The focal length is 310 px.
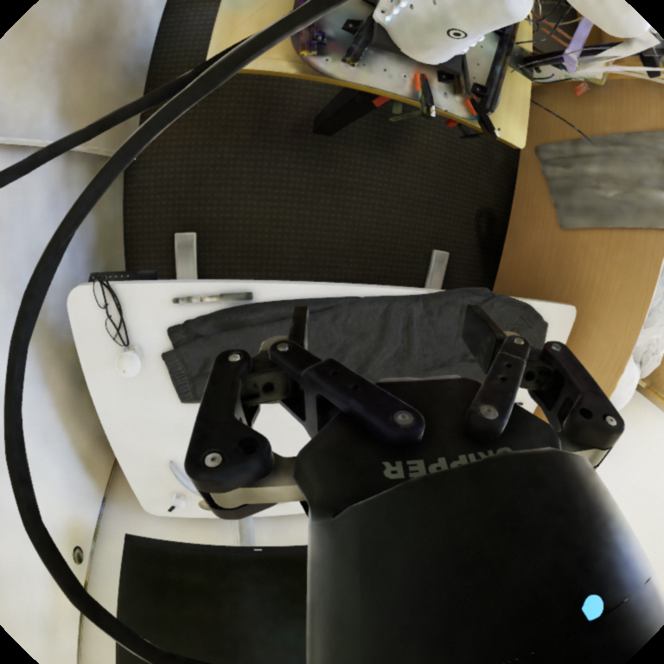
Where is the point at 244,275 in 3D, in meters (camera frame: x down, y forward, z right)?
(-0.239, 1.236, -0.370)

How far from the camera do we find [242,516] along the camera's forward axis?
0.08 metres

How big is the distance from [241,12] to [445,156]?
116.3 cm

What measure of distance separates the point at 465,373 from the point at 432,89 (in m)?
0.65

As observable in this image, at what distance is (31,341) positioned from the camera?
0.47 m

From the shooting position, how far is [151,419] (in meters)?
0.57

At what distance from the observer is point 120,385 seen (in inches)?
20.33

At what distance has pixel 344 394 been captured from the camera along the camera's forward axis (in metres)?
0.09

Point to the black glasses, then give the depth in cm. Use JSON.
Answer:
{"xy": [109, 326], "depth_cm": 45.1}

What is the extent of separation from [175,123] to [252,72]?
0.79 metres

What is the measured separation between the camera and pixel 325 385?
0.296 feet

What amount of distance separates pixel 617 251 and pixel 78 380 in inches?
68.17

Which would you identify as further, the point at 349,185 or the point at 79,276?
the point at 349,185

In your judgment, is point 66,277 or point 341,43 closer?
point 341,43

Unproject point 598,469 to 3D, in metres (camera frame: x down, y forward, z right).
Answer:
(0.712, 1.031, 1.377)

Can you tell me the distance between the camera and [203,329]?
1.667 feet

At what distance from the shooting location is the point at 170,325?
495 mm

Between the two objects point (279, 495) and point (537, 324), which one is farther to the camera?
point (537, 324)
